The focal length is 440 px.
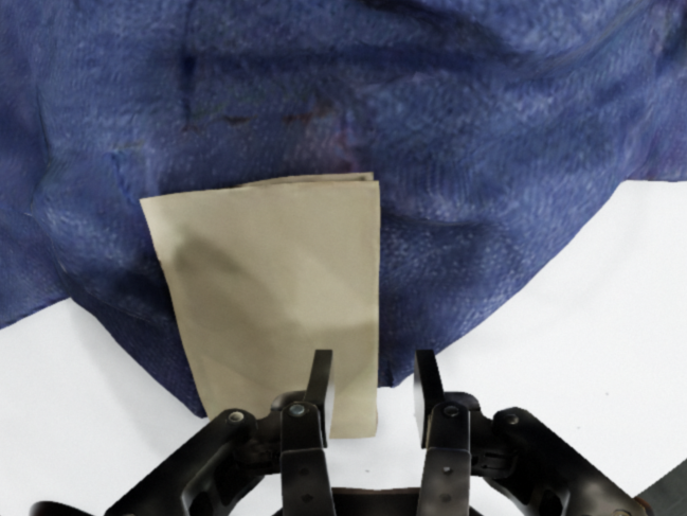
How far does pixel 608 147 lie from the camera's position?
0.18 m

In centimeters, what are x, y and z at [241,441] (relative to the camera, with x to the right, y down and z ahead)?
(-3.0, 5.4, 12.0)

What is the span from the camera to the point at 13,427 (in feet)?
0.98

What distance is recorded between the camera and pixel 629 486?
283 mm

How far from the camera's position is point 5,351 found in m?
0.27

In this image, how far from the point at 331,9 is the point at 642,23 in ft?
0.50

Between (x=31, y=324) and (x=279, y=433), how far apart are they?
24.0cm

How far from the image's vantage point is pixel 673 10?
0.15 m

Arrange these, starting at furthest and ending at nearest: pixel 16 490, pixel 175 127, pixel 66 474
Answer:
pixel 16 490, pixel 66 474, pixel 175 127

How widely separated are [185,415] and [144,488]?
189 mm

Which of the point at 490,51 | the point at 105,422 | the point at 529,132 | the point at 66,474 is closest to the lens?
the point at 490,51

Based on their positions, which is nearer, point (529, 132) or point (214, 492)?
point (214, 492)

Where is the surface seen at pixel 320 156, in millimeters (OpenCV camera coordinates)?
(-10, -43, 183)

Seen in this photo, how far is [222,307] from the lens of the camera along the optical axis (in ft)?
0.68

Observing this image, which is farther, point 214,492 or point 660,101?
point 660,101

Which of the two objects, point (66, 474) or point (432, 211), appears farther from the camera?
point (66, 474)

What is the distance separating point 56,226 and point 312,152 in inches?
5.26

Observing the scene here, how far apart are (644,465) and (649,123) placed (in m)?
0.27

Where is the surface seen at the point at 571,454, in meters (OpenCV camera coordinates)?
(0.063, 0.055, 0.102)

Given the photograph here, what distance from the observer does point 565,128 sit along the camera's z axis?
18.1 cm

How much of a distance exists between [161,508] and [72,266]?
0.15 metres

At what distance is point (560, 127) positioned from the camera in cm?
18.1

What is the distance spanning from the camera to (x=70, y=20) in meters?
0.17
